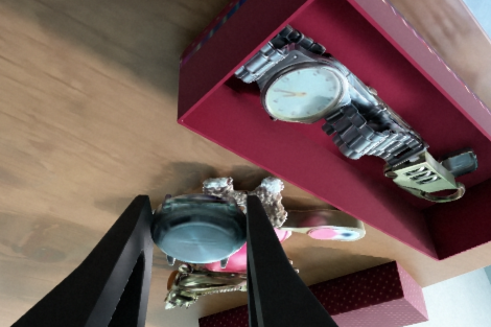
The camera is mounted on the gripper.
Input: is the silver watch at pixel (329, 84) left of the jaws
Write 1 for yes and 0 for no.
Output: 0
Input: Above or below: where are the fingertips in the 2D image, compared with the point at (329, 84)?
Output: below
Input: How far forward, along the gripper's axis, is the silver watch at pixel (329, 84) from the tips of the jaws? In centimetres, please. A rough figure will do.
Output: 6
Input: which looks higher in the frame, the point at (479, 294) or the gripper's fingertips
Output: the gripper's fingertips
